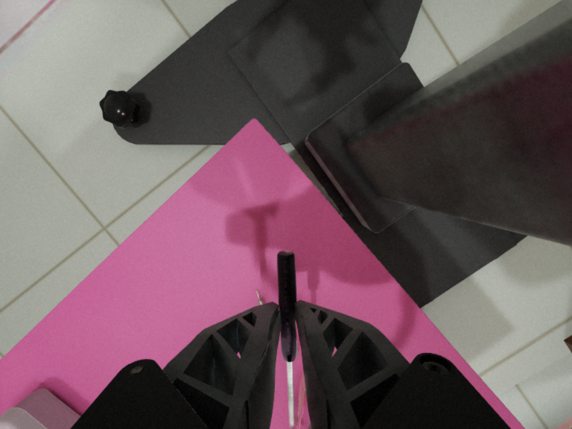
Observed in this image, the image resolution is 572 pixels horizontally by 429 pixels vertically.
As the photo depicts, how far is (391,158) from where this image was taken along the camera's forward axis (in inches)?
12.08

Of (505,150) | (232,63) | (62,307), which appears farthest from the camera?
(232,63)

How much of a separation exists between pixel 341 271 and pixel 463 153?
0.116 metres

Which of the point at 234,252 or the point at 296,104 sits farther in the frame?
the point at 296,104

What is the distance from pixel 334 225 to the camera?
0.164 metres

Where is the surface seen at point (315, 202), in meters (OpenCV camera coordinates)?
(0.017, -0.007, 0.162)

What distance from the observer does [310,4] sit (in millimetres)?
511

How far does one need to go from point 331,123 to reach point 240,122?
186mm

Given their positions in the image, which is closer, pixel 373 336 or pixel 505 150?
pixel 373 336

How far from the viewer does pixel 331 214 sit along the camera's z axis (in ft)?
0.534

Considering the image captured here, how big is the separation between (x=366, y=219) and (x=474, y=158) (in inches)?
12.58

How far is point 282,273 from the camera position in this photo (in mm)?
109

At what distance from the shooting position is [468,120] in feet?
0.530

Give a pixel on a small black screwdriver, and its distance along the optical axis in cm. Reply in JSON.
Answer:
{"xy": [290, 276], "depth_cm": 10.9}

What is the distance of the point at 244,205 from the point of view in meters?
0.162

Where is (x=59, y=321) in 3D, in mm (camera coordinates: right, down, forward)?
(-142, 67, 173)

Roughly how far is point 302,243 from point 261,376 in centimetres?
10.3

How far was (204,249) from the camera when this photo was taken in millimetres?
166
